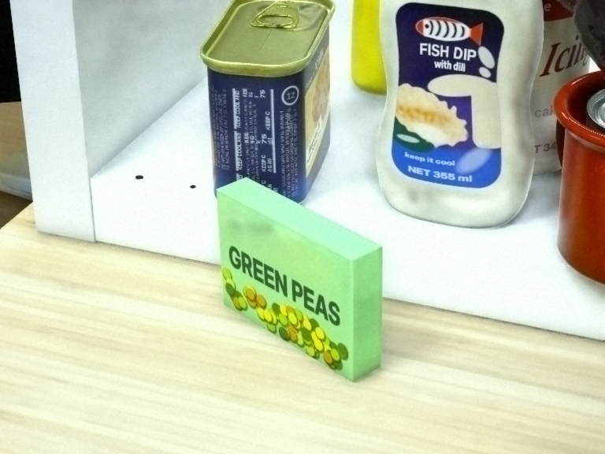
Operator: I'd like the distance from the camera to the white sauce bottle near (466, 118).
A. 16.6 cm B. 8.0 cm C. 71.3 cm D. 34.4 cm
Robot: C
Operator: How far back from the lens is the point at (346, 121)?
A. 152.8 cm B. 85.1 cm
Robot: B
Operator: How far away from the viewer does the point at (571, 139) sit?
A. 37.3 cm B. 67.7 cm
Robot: B
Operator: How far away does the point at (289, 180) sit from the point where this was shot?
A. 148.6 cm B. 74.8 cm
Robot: B
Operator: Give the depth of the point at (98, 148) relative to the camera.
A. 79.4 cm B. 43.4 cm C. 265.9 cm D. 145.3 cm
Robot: A
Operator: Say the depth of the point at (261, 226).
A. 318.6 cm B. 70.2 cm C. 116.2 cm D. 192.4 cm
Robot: B
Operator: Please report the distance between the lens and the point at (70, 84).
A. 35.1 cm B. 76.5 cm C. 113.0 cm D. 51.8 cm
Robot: B
